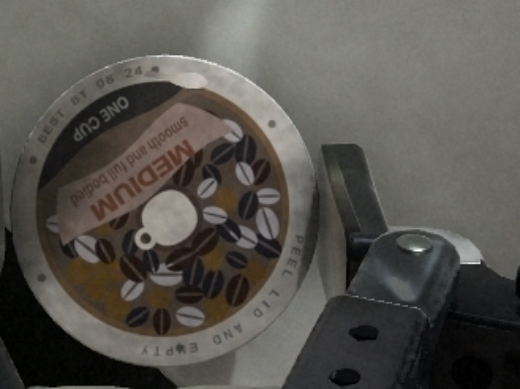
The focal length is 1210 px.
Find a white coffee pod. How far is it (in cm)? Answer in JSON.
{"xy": [146, 203], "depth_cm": 19.7}
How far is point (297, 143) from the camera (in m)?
0.199
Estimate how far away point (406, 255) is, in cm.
15.5
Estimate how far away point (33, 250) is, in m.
0.197
